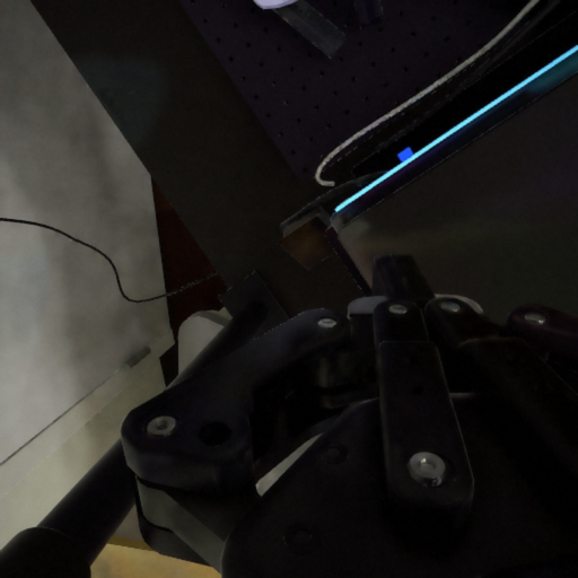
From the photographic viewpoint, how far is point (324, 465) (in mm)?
80

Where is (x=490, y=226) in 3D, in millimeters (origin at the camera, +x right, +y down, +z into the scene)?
(168, -52, 418)

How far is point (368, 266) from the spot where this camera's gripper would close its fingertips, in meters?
0.278

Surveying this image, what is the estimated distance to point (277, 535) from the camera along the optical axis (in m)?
0.069

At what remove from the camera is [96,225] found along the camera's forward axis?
1.173m

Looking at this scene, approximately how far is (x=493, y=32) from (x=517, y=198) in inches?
9.11

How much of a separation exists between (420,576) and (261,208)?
585mm

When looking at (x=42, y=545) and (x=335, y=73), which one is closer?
(x=42, y=545)

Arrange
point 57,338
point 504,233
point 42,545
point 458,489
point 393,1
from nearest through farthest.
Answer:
point 458,489 → point 42,545 → point 504,233 → point 393,1 → point 57,338

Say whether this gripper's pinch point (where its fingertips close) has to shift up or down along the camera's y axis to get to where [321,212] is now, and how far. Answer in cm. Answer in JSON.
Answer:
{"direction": "up", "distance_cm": 7.7}

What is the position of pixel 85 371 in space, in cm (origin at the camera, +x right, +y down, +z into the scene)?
(-45.4, 18.5, 111.7)

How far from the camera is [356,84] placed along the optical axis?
563 millimetres

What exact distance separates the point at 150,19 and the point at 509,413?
646 millimetres

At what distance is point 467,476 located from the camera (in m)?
0.069

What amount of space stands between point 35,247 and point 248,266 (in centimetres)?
54.0

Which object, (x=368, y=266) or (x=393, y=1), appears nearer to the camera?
(x=368, y=266)

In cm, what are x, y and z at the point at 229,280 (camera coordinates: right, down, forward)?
(-7.8, -1.1, 66.1)

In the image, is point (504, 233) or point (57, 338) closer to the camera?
point (504, 233)

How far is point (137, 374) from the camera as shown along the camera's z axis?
1341 millimetres

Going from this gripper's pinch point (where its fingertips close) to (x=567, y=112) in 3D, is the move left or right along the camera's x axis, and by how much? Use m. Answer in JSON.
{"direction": "right", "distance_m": 0.181}

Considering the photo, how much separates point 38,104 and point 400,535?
3.672 feet

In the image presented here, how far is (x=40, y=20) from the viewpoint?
3.259ft

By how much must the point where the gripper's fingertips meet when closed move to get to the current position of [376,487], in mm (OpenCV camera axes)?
(-21, 32, -93)

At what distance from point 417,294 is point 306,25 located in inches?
19.22

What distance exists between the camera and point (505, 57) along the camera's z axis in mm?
543

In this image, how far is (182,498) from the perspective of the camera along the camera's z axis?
8.3 centimetres

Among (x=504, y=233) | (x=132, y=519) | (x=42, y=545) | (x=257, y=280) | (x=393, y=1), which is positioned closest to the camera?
(x=42, y=545)
